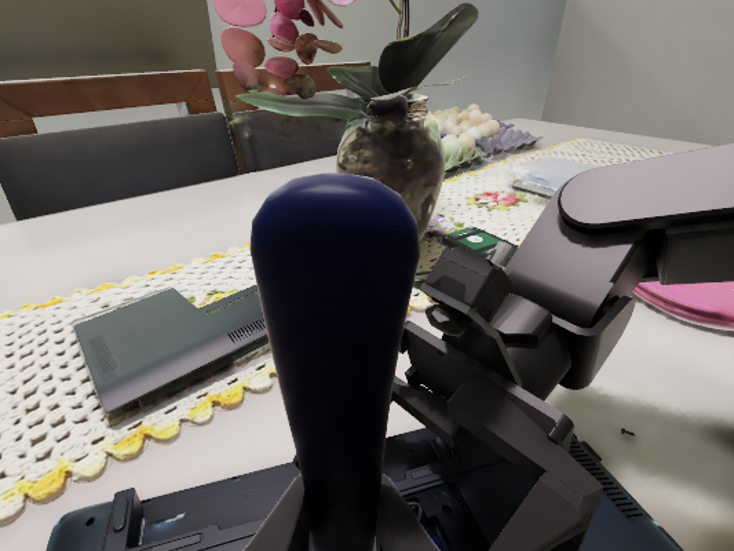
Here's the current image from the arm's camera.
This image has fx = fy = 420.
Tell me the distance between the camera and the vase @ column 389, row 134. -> The range from the camera to the vase @ column 389, row 134 is 51.9cm.
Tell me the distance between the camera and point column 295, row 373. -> The range from the camera to point column 295, row 373 is 7.1cm.
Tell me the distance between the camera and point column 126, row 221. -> The range from the camera to point column 126, row 221 is 70.6cm.
